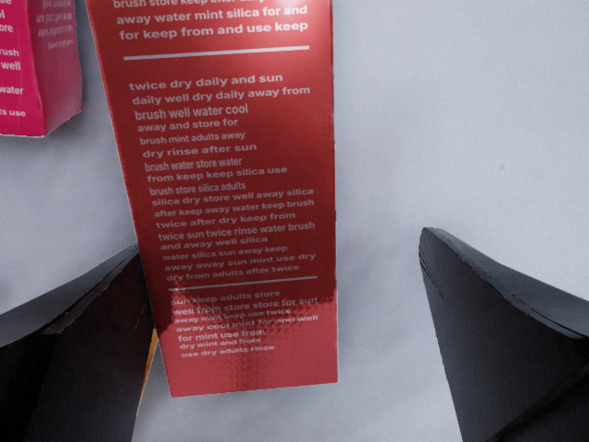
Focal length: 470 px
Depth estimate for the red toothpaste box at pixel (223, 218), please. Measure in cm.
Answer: Depth: 12.4 cm.
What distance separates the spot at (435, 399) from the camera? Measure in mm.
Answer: Estimated at 211 mm.
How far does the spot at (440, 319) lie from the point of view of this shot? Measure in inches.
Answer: About 5.2 in from the camera.
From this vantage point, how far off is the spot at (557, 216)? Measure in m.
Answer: Its depth is about 0.175 m.
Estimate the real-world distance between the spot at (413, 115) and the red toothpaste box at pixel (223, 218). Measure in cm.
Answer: Somewhere around 7.4 cm.
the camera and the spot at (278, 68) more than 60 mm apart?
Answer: yes
